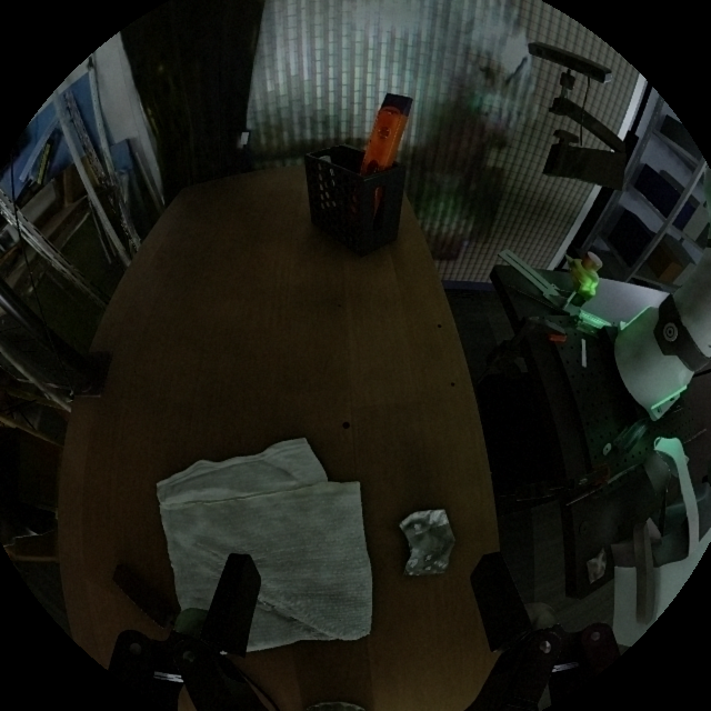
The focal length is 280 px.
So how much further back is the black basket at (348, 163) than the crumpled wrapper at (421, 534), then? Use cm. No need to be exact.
16 centimeters

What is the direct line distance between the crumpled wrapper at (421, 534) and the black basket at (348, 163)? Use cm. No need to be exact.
52 centimeters

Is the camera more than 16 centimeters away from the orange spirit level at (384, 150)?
yes

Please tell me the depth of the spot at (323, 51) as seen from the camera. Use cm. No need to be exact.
44 centimeters

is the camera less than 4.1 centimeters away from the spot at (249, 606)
no

